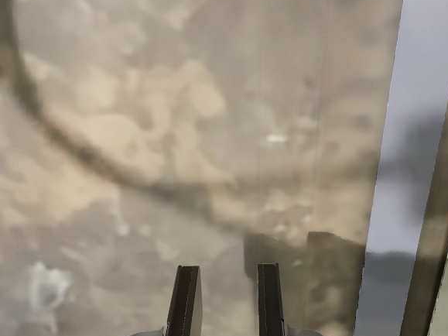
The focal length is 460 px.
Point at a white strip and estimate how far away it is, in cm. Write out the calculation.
Pixel: (411, 138)
Endpoints: (377, 167), (431, 178)
Size in the image = √((431 - 377)² + (178 - 167)²) = 55 px
Actual size ≈ 2.0 cm
Distance from the camera = focal length × actual size / size in the image = 460 × 2.0 / 55 = 16.7 cm
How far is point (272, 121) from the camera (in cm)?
15.8
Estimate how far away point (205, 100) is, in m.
0.155
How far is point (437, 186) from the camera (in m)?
0.168
